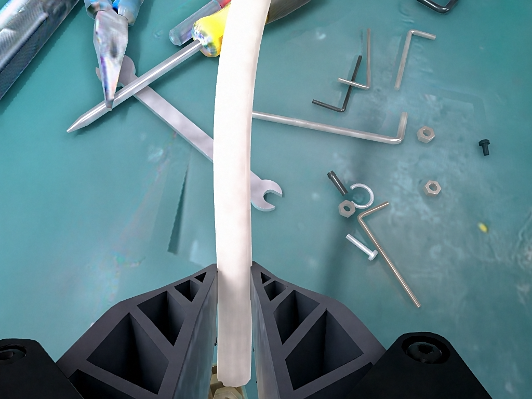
To grab the blue handled needle nose pliers at 105,35, do I steer left or right?
A: left
B: right
A
Where do I need to move, side to side and up and down, to be pointing at the long silver hex key at 395,139?
A: 9.1 cm to the left, 2.1 cm up
B: 9.1 cm to the left, 2.1 cm down
C: 9.1 cm to the right, 2.1 cm up
D: 9.1 cm to the right, 2.1 cm down
C
In the robot's wrist image, does the tool tip move up or down to aim at the blue handled needle nose pliers at 105,35?
A: down
B: up
B
